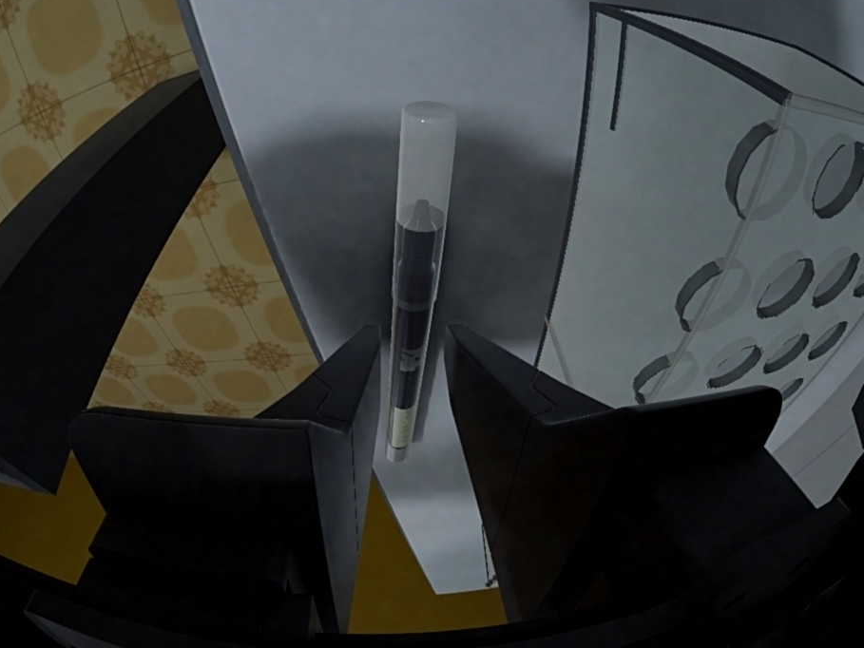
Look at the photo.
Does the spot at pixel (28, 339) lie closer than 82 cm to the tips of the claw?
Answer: Yes.
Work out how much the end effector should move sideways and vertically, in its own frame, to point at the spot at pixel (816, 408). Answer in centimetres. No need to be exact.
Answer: 33 cm to the right, 11 cm down.
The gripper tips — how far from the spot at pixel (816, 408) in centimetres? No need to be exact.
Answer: About 35 cm.
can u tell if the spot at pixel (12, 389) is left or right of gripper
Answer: Left.
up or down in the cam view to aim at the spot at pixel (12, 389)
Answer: Down.
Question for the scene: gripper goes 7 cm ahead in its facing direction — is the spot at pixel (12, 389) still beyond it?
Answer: Yes.
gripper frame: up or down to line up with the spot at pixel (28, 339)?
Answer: Down.
